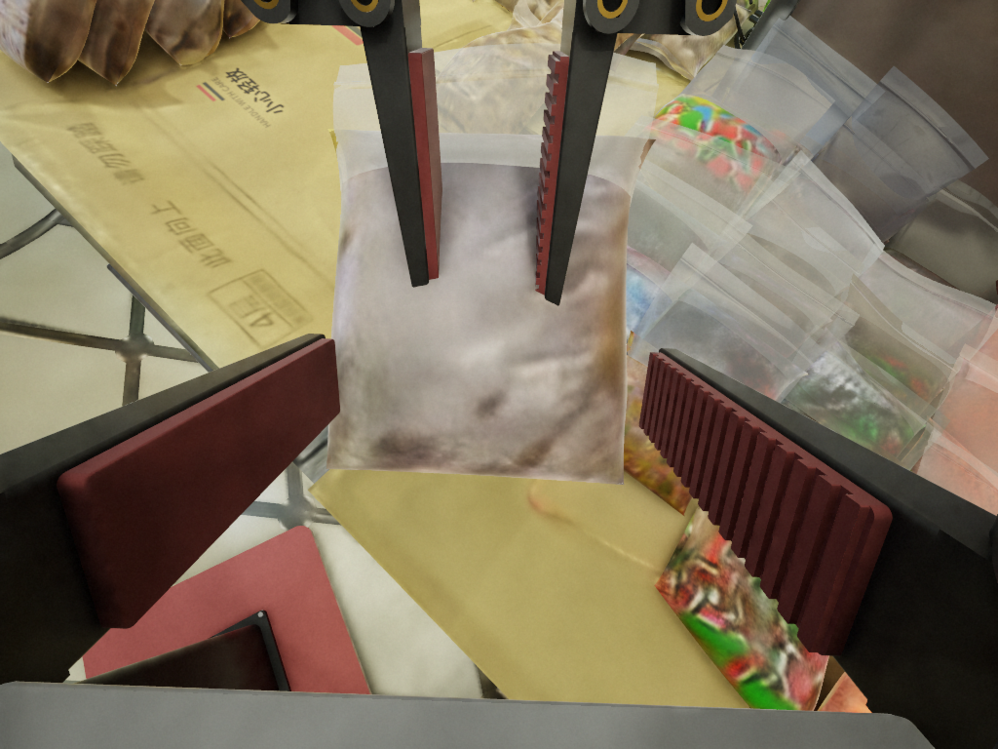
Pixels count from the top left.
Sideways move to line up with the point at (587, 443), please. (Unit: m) Just about 0.032 m right.
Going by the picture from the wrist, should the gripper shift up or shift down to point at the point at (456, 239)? Move the hand up.
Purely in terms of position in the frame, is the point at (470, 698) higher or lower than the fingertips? The point at (470, 698) is lower in the frame.
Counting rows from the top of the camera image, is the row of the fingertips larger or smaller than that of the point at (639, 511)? The row number is smaller for the fingertips.
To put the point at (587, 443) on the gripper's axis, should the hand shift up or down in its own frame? Go down.
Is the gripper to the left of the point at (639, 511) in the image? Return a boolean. True
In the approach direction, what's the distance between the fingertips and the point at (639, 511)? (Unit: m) That'd be 0.181 m.
